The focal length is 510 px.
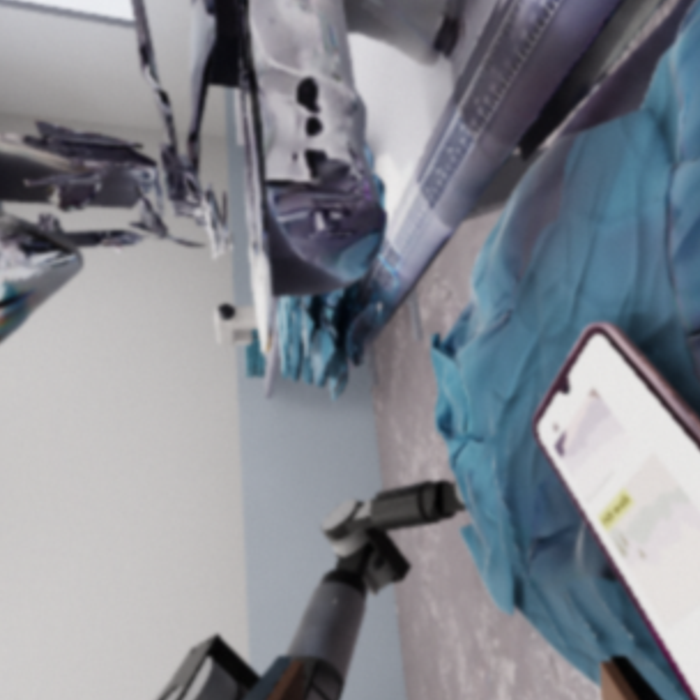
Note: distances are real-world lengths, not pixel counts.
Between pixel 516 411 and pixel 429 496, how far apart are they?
0.461m

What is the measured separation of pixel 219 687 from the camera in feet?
1.742

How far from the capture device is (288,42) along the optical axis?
26.0 cm

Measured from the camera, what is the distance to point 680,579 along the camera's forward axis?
0.162 m

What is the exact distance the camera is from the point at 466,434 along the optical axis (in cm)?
37.9

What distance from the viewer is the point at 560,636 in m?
0.301

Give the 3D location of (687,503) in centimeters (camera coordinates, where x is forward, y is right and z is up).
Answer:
(15.8, 12.2, -5.4)

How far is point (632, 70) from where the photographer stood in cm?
29.9

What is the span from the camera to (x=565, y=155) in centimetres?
28.2

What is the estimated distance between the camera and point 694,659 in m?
0.158

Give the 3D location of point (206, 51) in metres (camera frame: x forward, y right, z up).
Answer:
(0.256, -0.059, 0.139)

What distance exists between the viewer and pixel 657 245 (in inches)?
7.10

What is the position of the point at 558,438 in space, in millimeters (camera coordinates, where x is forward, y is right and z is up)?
(225, 103, -42)
